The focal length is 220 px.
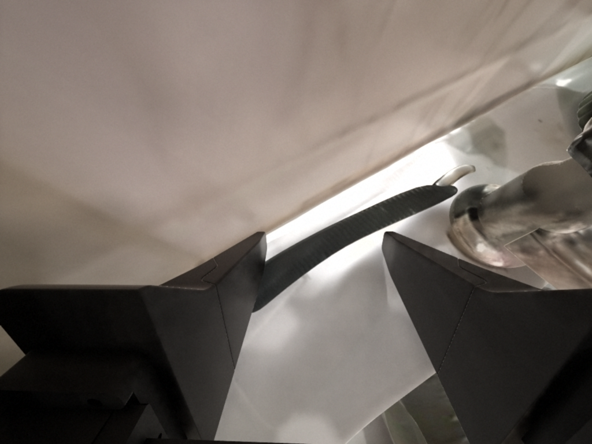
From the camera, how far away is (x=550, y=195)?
0.259 feet

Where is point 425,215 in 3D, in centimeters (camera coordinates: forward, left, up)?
(11.9, -7.2, 0.3)

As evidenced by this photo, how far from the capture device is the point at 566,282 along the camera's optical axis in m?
0.084

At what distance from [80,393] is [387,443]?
23.4 centimetres

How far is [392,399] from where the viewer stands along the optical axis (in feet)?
0.298

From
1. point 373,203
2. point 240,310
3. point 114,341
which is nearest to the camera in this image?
point 114,341

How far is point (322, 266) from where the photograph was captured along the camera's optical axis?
0.111 m

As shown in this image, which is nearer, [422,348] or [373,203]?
[422,348]

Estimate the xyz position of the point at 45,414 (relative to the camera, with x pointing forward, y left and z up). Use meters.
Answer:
(0.036, 0.042, -0.032)

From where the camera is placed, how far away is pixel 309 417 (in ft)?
0.290

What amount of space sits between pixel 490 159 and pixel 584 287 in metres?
0.081

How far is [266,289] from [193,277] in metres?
0.045

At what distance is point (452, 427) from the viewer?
157mm

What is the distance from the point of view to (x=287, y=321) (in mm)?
102

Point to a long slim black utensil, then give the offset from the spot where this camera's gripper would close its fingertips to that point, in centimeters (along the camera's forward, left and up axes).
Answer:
[273, 278], offset (-0.6, 2.5, -1.7)

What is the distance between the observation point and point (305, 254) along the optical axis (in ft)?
0.350

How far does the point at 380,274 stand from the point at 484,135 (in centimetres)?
11.6
